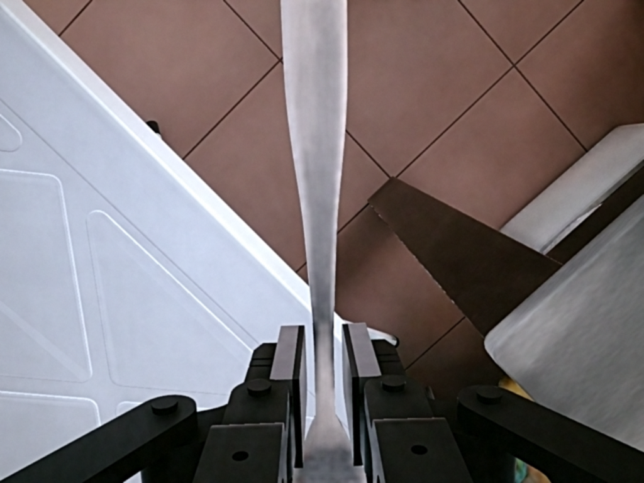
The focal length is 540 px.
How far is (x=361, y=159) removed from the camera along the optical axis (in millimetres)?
1008

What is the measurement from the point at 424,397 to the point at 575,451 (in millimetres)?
29

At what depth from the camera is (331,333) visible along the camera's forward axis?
0.490 ft

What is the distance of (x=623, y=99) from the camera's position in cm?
99.7

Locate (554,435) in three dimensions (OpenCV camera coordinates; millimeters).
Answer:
(40, 33, 93)

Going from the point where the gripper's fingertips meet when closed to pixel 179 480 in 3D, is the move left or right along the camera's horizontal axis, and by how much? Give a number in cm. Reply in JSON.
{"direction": "left", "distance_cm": 2.8}

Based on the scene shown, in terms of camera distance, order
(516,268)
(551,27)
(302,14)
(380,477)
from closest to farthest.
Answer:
(380,477) < (302,14) < (516,268) < (551,27)

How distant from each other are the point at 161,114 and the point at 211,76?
4.48 inches

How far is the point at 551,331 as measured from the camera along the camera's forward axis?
0.910 feet

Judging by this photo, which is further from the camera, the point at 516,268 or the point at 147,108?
the point at 147,108

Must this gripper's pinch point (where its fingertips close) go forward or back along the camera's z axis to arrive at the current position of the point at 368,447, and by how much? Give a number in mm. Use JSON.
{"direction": "back", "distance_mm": 39}

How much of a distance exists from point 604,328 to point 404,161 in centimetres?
75.8

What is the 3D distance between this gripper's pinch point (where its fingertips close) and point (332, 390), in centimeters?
0.8

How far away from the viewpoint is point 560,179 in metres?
0.998

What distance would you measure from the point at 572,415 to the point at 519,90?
0.825 m

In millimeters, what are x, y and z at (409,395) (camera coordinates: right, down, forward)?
(17, 31, 108)

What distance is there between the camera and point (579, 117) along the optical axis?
1.001m

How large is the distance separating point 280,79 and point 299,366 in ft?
2.996

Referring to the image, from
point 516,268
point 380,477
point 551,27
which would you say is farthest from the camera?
point 551,27

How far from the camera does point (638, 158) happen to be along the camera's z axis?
0.825 m

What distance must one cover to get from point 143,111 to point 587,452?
1005mm

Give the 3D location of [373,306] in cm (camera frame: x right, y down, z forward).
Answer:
(10.1, 12.8, 106.5)

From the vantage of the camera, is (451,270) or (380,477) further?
(451,270)

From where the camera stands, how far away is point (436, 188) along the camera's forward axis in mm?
1022

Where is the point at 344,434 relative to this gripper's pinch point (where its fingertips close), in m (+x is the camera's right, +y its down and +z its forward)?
(0.006, 0.022, 0.008)

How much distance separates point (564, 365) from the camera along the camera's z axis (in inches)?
11.08

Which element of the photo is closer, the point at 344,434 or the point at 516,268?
the point at 344,434
